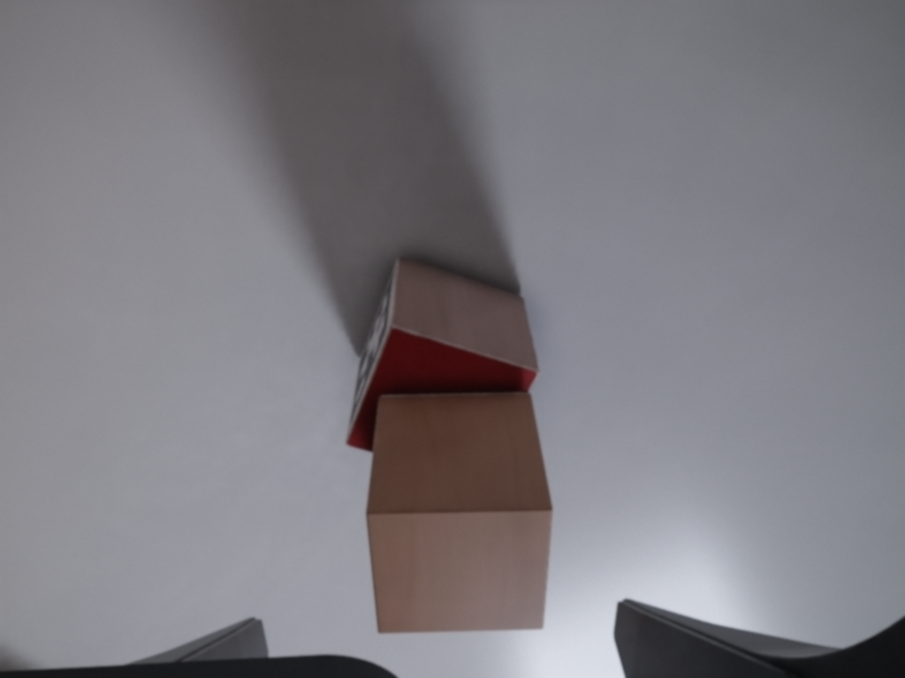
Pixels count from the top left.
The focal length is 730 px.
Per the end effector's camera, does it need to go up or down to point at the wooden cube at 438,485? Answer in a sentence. To be aimed dead at the wooden cube at 438,485, I should move in my camera view up.
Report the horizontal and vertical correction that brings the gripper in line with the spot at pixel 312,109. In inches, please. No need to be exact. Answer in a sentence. For a straight-on approach to the spot at pixel 312,109, shift the end effector 1 inch left and 4 inches up.
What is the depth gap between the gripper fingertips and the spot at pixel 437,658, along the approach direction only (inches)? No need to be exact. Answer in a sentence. The gripper's remaining advance to be level with the spot at pixel 437,658 is 4 inches.
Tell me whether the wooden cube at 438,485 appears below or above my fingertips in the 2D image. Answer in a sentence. In the 2D image, the wooden cube at 438,485 is above the fingertips.
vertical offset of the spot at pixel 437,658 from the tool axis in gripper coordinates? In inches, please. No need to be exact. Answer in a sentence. The up/down offset of the spot at pixel 437,658 from the tool axis, in the tool frame, is 6 inches down.
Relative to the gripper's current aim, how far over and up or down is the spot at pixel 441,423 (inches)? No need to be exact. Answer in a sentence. The lateral and vertical move bringing the gripper in line with the spot at pixel 441,423 is 0 inches right and 1 inch up.
